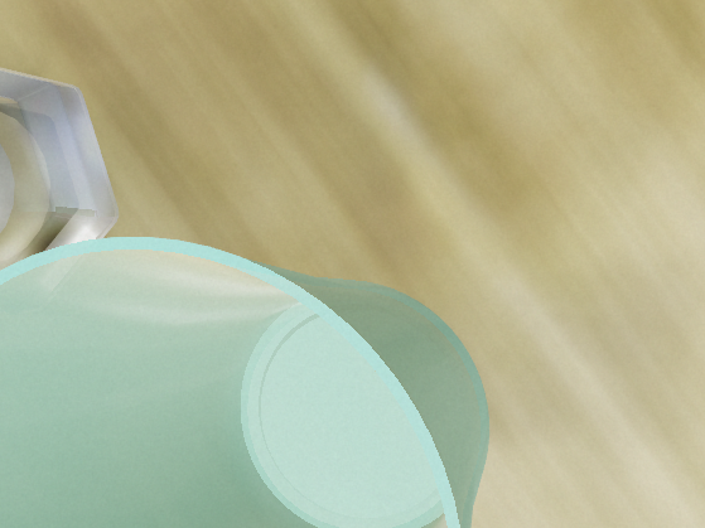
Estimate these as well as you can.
Work out how far pixel (642, 357) is from the camera's viewpoint. I need it in centimeters. 18.4 cm.
How far back from the lens is pixel (544, 62) (centimeters)? 18.6 cm.
How far away from the viewer does pixel (600, 35) sit (centimeters)? 18.2 cm.
From where this photo was taken, how far away is pixel (513, 378) (centimeters)? 19.3 cm.
How far from the camera would you say pixel (405, 233) is (centimeters)? 19.8 cm.
